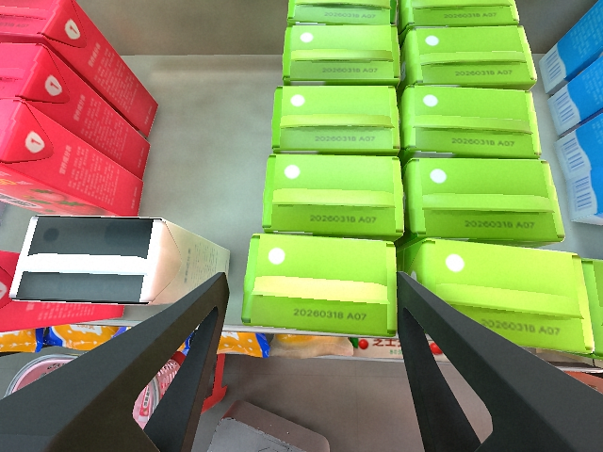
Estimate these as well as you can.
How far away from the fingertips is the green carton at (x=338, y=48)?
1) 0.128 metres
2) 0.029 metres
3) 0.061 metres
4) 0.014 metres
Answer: 1)
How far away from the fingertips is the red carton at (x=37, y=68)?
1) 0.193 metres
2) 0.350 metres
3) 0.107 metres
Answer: 1)
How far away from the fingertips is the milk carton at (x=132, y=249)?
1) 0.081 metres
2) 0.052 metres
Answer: 1)
